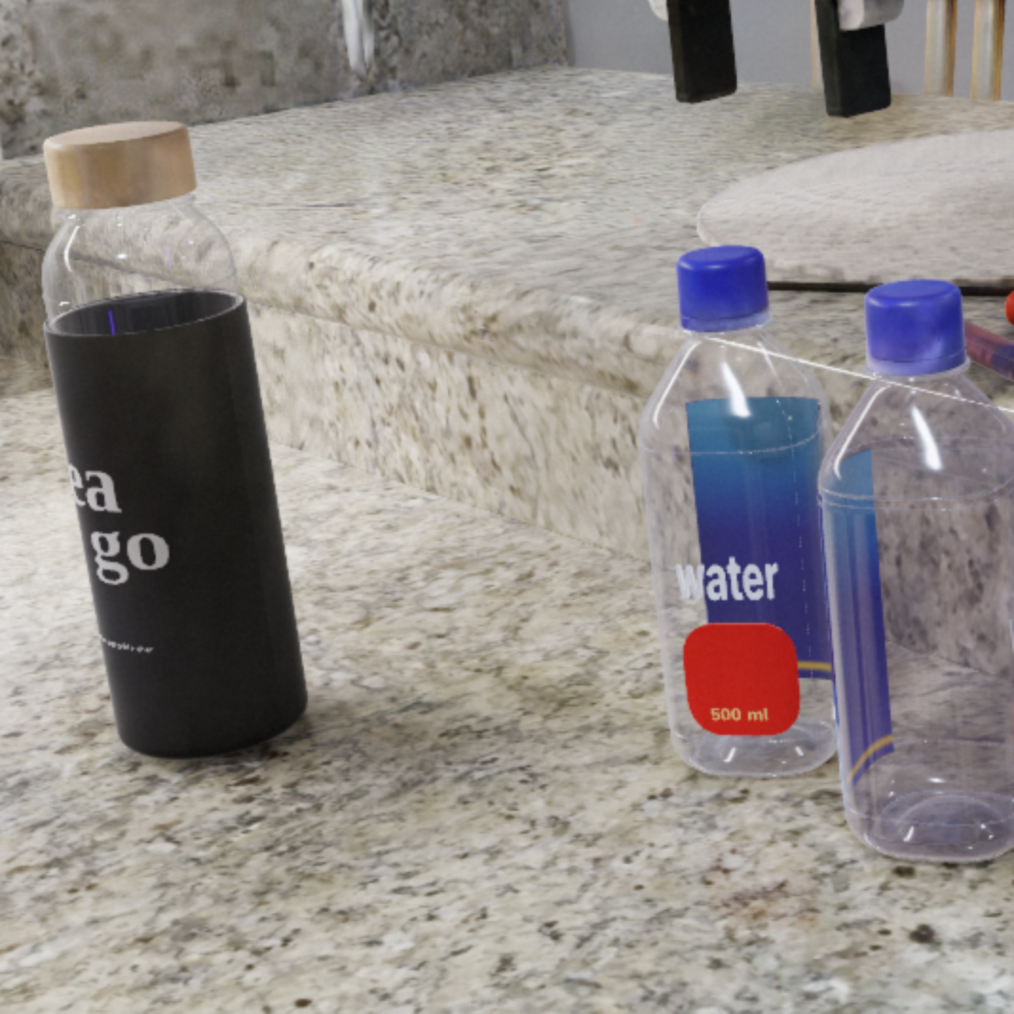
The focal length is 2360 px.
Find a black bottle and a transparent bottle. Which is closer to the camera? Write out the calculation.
Black bottle: at (128, 386), depth ~ 82.6 cm
Transparent bottle: at (931, 775), depth ~ 73.2 cm
Comparison: 73.2 < 82.6
Answer: transparent bottle
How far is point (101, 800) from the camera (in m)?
0.846
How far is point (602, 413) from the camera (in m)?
1.043
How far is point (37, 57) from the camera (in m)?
1.579
